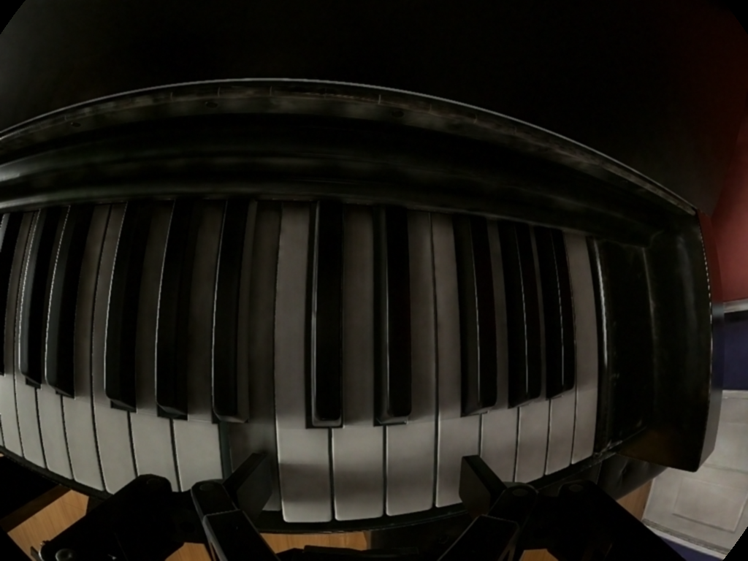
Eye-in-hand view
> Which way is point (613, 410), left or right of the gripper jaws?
right
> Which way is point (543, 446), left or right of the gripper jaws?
right
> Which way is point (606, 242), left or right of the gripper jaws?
right
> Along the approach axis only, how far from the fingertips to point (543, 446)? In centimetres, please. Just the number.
0.8
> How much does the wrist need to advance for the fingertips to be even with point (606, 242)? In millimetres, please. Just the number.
18
